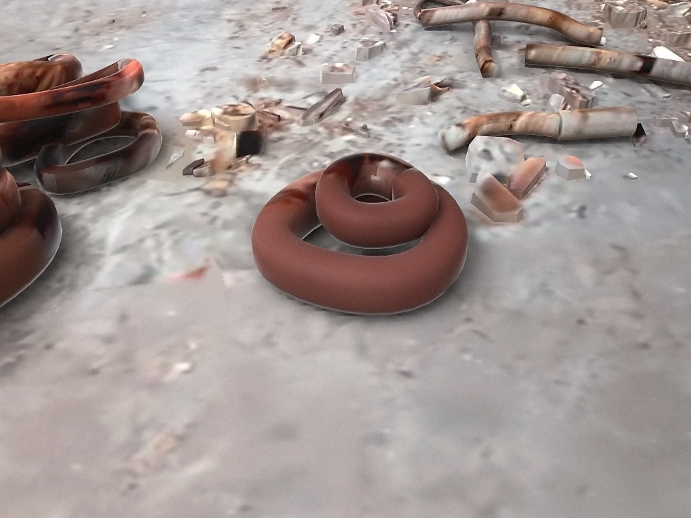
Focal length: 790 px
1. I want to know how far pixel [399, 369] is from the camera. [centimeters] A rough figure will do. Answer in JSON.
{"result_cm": 16}
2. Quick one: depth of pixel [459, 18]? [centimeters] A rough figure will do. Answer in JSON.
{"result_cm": 27}
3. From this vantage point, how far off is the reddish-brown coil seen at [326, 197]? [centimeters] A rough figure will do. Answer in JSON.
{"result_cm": 17}
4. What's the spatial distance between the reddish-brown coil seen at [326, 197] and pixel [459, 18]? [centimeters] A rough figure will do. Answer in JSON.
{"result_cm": 13}
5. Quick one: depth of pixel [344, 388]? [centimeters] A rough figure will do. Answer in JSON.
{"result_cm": 15}
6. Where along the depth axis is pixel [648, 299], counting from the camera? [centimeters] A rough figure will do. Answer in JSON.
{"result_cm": 17}
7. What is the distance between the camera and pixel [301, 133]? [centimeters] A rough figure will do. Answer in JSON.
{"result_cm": 23}
